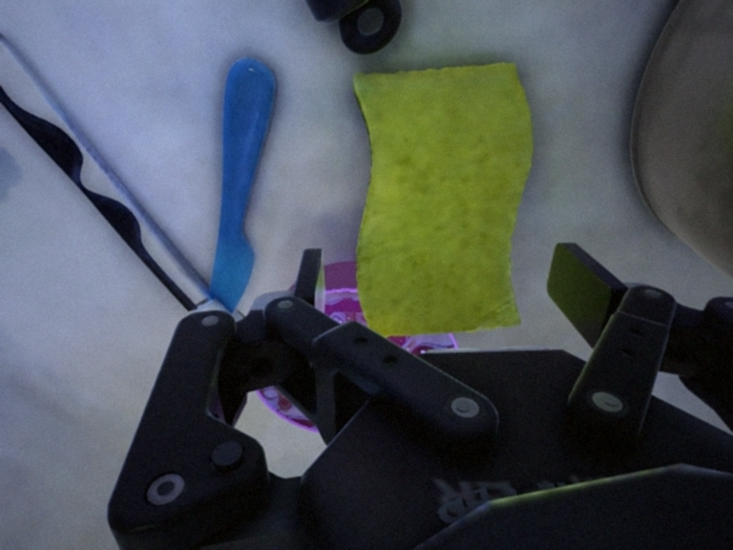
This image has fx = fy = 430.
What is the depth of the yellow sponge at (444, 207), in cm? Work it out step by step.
Physical span: about 11.4 cm
Edges: (442, 68), (446, 334)
Span in the image = sqrt((446 - 442)^2 + (334 - 68)^2) = 266 px
Distance from the camera = focal length * physical span / span in the image = 430 * 11.4 / 266 = 18.4 cm
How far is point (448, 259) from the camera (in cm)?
19.3
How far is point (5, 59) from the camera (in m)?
0.193
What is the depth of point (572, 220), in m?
0.248
